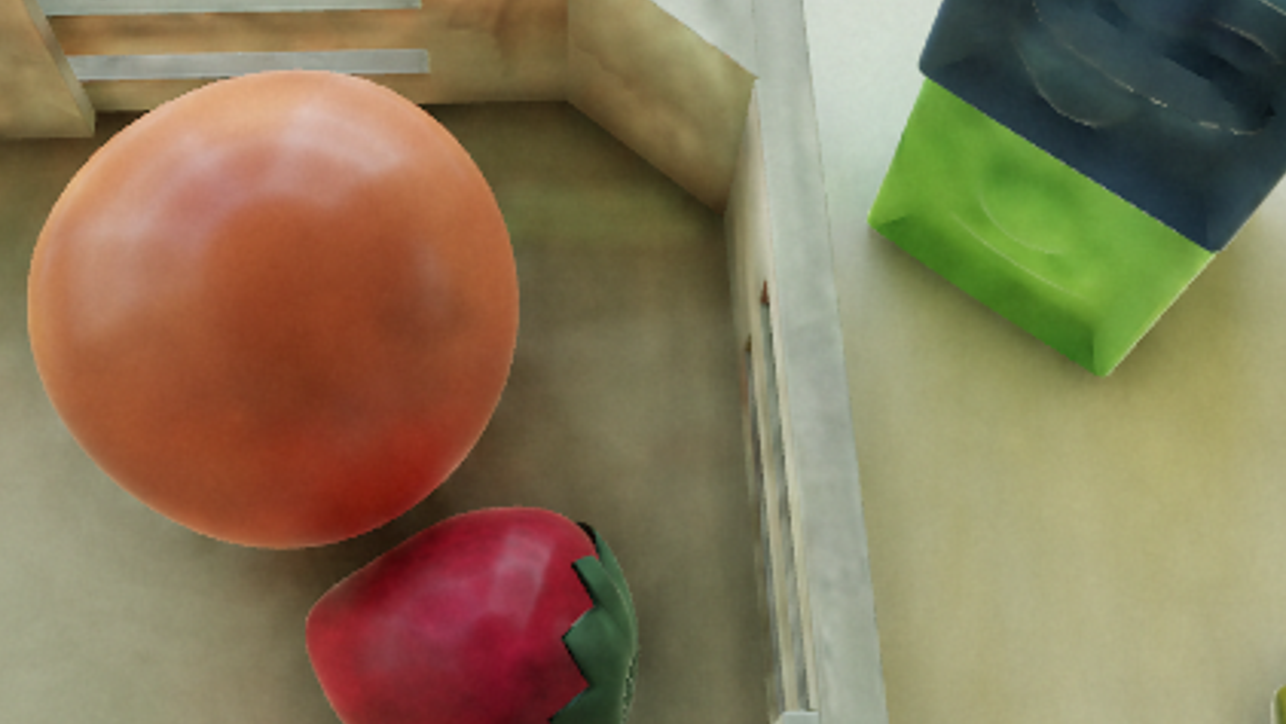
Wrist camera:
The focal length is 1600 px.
Is the orange small enough across to fit a 5 cm opening? (yes/no)
Answer: no
From where this photo was taken, how far away is the orange? Round it.
Answer: 21 cm
